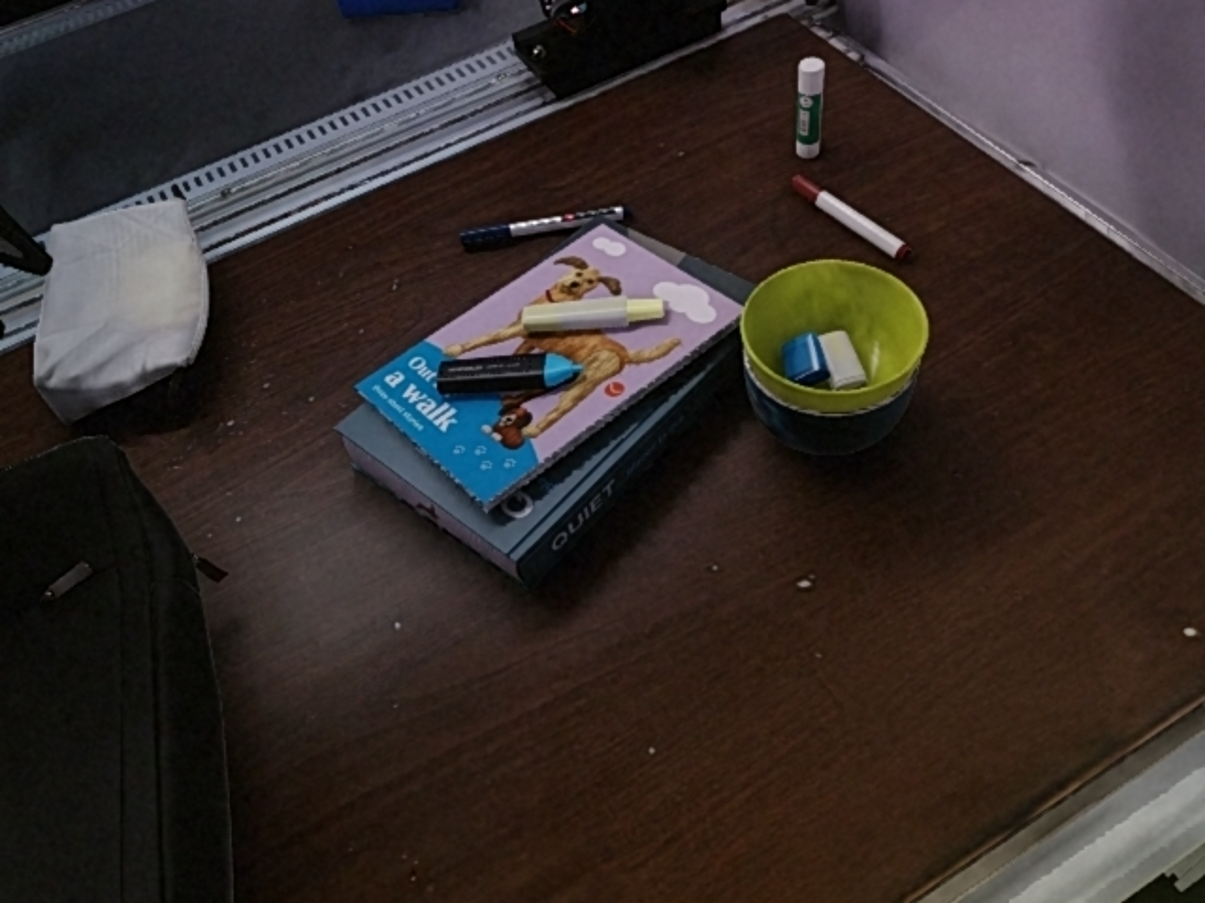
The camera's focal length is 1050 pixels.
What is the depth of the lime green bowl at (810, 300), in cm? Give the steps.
True size ≈ 11.2 cm
Edges: (741, 335), (928, 335)
Apparent size = 928 - 741 = 187 px
Depth = focal length · true size / apparent size = 1050 · 11.2 / 187 = 62.9 cm
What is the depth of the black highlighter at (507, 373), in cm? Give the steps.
True size ≈ 9.7 cm
Edges: (436, 379), (583, 367)
Apparent size = √((583 - 436)² + (379 - 367)²) = 147 px
Depth = focal length · true size / apparent size = 1050 · 9.7 / 147 = 69.3 cm
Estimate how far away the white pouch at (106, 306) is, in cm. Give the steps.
True size ≈ 12.7 cm
Edges: (39, 322), (208, 284)
Apparent size = √((208 - 39)² + (322 - 284)²) = 173 px
Depth = focal length · true size / apparent size = 1050 · 12.7 / 173 = 77.1 cm
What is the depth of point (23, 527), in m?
0.63
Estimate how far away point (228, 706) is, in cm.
63.3
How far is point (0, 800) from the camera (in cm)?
51.1
